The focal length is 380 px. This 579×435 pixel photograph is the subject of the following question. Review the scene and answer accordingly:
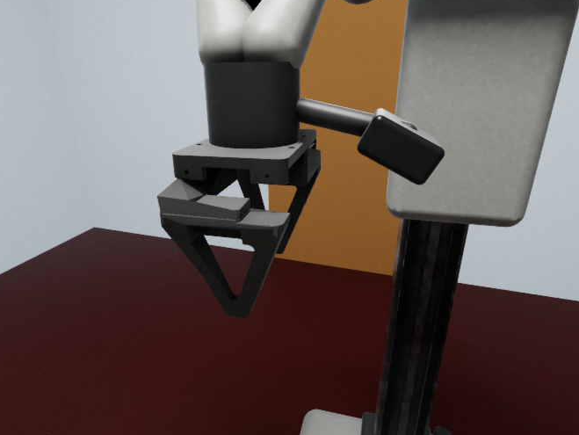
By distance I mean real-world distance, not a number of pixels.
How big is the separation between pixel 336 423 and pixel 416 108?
886mm

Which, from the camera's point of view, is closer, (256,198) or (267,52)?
(267,52)

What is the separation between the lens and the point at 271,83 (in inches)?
8.15

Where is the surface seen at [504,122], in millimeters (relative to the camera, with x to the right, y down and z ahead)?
(246, -109, 455)

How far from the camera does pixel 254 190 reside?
1.010 ft

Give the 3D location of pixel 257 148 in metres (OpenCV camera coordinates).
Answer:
(-0.018, -0.039, 0.217)

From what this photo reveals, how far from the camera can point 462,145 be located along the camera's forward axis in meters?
0.473

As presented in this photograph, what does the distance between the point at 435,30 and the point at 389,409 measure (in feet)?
2.293

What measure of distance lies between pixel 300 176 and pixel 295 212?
0.218 ft

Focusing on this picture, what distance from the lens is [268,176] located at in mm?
200

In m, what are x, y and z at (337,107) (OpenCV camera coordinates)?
(0.027, -0.063, 0.223)

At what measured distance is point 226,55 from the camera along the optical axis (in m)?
0.210

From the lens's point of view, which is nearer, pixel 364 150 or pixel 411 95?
pixel 364 150

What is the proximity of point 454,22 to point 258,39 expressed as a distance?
0.322 m

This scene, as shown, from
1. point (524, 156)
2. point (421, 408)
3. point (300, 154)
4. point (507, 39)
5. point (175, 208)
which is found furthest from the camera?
point (421, 408)

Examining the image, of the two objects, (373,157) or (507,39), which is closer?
(373,157)

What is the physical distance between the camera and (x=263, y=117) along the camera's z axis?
0.211 meters

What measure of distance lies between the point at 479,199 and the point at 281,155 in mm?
377

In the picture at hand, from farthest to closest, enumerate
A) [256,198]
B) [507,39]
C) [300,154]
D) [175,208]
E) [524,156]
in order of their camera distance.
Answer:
[524,156]
[507,39]
[256,198]
[300,154]
[175,208]

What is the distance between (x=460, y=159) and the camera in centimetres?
47.9

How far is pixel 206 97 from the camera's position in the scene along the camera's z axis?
8.79 inches

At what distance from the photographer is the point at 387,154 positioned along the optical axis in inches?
8.19

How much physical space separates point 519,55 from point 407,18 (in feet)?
0.416
